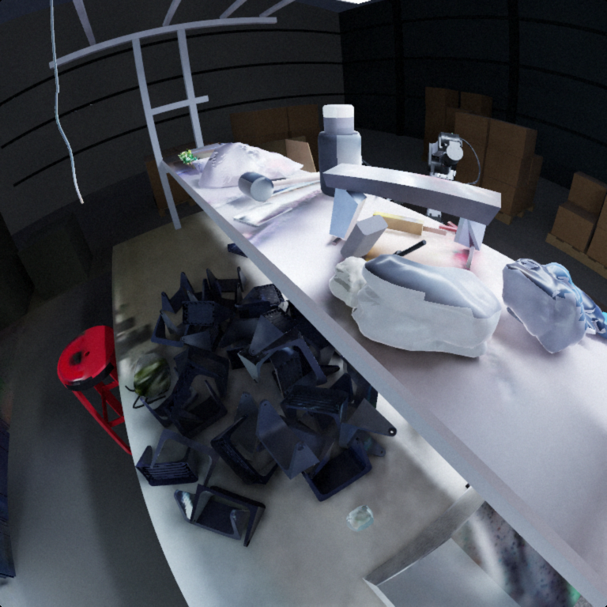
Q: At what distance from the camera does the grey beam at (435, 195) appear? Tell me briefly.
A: Around 12.7 inches.
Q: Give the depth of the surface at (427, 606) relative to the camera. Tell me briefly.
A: Depth: 7.9 inches.
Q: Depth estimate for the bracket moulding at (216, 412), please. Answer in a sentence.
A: I'd say 27.8 inches.
